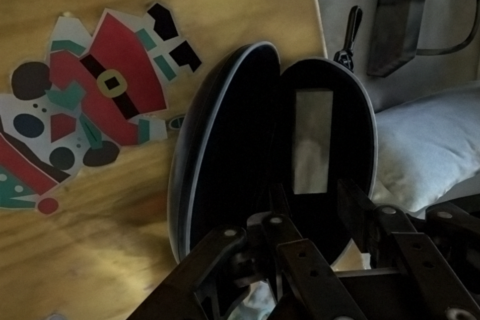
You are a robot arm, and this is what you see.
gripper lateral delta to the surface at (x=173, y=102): 0.08 m to the left.
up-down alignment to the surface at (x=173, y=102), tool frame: 0.04 m up.
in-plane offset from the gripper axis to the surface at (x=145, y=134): 0.10 m to the left / 0.02 m up.
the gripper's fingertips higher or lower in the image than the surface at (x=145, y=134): Lower.
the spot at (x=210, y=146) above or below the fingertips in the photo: Above.
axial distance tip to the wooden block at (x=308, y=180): 0.06 m.
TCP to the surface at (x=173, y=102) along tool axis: 0.06 m.
